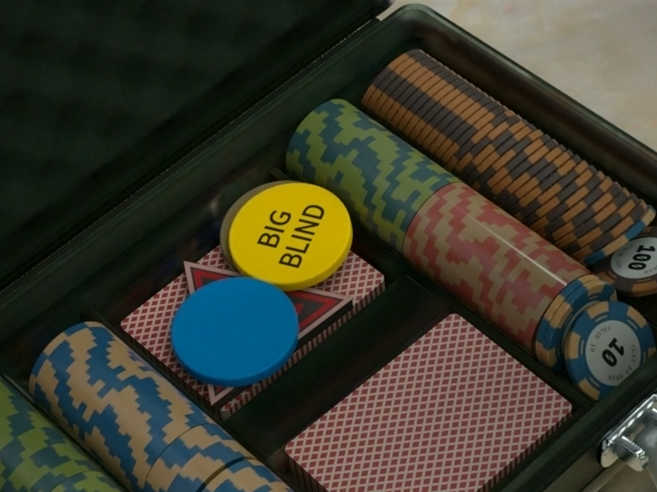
> Let me know the depth of the spot at pixel column 40, row 417.
approximately 68.2 cm
> Where along the depth axis is the yellow round disc seen at column 300, row 219, counting from the camera?
approximately 73.8 cm
> Work out how far the blue round disc seen at column 254, row 319 is from the camera's viewpoint.
approximately 71.1 cm
> What's the depth of the spot at pixel column 347, row 24 in this frame?
approximately 78.8 cm
